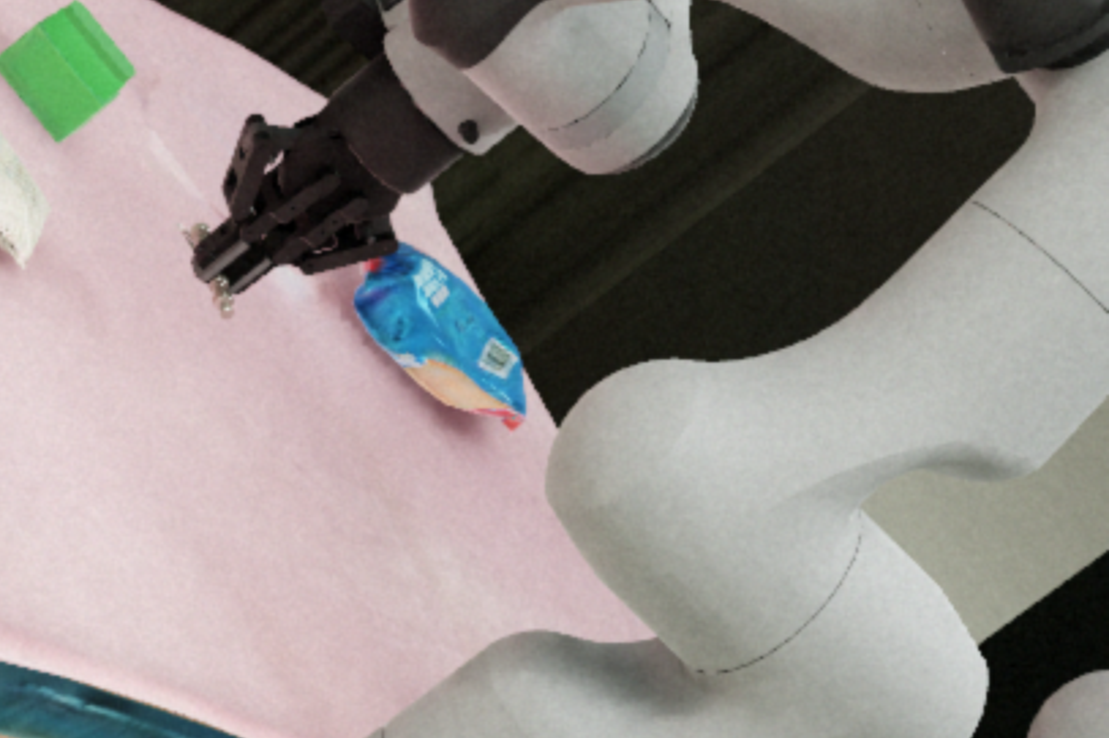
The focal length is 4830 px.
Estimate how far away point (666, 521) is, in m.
2.198
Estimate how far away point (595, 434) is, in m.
2.214
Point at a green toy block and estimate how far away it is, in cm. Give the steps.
Location: (77, 58)
Endpoints: (32, 27), (101, 111)
Apparent size = sqrt((101 - 32)^2 + (111 - 27)^2) = 109 px
Actual size: about 6.7 cm
Depth = focal length * actual size / apparent size = 4830 * 6.7 / 109 = 296.9 cm
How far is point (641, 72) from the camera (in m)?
2.622
